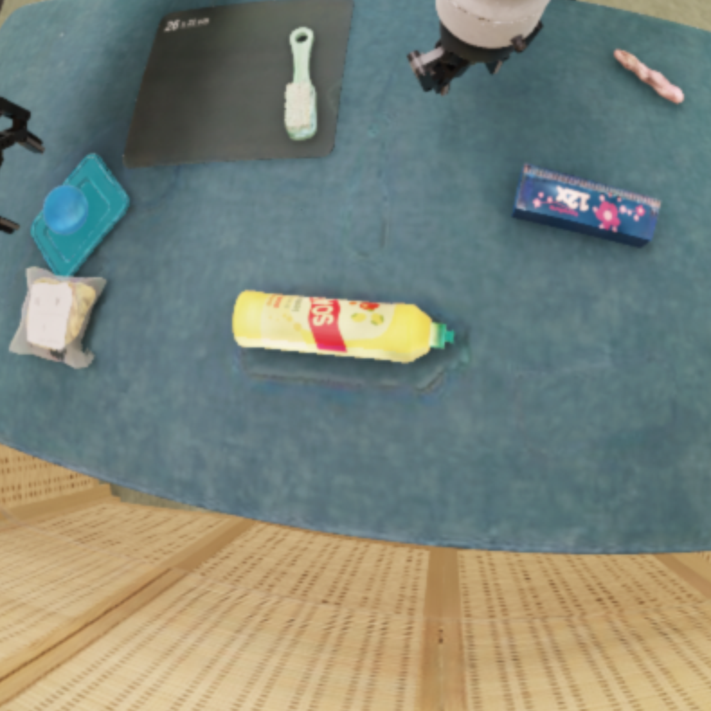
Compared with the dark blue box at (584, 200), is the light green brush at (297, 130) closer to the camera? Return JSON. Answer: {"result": false}
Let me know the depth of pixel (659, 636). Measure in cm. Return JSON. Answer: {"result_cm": 61.4}
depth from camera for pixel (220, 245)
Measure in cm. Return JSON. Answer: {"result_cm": 61.4}
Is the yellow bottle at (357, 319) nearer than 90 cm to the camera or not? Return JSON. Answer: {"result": true}
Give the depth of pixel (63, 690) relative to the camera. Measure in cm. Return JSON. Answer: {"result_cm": 47.2}
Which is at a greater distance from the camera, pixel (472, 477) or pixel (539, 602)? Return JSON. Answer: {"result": "pixel (539, 602)"}
